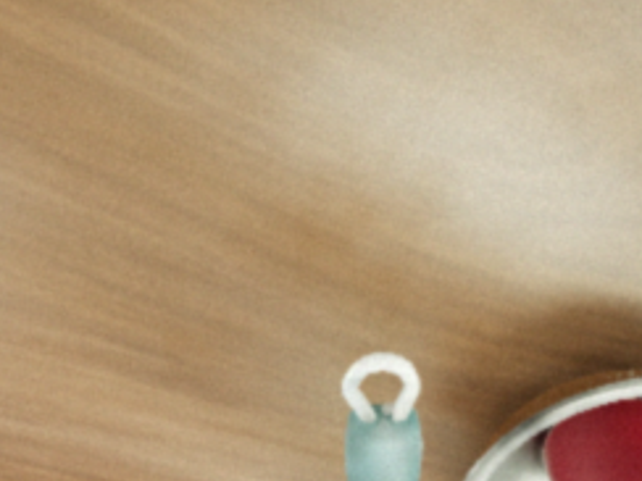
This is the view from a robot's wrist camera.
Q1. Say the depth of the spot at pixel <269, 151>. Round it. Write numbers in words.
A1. twelve centimetres

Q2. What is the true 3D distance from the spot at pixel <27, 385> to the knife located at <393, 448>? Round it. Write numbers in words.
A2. thirteen centimetres

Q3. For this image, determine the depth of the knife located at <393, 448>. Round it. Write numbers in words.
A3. eight centimetres

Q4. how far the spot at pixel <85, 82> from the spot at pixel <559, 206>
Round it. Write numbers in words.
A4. eleven centimetres

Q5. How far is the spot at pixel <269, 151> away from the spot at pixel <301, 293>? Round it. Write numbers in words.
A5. four centimetres

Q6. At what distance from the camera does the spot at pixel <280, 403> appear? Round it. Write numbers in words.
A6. fifteen centimetres

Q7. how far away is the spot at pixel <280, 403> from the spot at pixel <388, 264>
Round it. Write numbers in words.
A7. six centimetres

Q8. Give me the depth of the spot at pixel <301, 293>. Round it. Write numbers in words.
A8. fourteen centimetres

